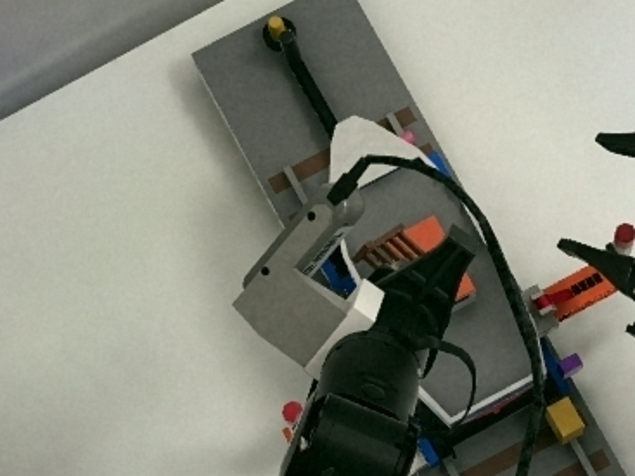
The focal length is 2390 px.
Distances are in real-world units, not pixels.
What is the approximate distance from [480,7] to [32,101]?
37.7 centimetres

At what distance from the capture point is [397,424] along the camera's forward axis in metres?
1.281

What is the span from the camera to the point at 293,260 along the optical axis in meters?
1.374

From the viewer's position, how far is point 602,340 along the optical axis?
181.7 cm

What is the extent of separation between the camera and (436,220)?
1.655 metres

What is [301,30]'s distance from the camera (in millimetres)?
1877

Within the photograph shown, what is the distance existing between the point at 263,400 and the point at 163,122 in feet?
0.804

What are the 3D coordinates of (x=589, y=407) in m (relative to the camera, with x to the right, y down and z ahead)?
(0.205, 0.128, 1.802)

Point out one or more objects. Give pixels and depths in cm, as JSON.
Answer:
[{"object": "yellow block", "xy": [559, 411], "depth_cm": 174.8}, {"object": "black rod", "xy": [320, 104], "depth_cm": 184.0}]

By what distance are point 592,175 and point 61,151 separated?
16.65 inches

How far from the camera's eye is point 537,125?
187.5 cm

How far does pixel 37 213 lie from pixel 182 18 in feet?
0.699

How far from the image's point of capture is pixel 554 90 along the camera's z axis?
1.883 m

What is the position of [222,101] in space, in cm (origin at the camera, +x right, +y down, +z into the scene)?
(-7.4, -10.7, 186.7)

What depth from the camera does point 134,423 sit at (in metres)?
1.835
